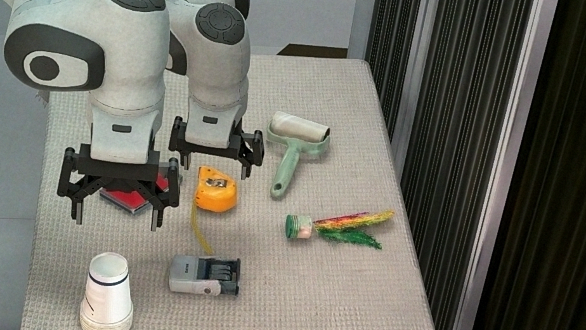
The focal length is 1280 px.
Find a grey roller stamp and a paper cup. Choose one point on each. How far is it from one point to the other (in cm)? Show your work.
Grey roller stamp: pixel (203, 276), depth: about 192.1 cm
Paper cup: pixel (113, 297), depth: about 178.7 cm
Difference in the image plane: about 11.6 cm
Depth difference = 192.1 - 178.7 = 13.4 cm
Total distance = sqrt(difference in the image plane^2 + depth difference^2) = sqrt(11.6^2 + 13.4^2) = 17.7 cm
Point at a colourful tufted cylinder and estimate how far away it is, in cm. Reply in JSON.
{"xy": [295, 222], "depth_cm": 202.7}
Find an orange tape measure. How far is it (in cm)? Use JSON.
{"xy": [221, 188], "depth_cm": 206.3}
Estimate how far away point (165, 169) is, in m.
1.544
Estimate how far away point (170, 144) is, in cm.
198.3
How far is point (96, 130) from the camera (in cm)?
143.1
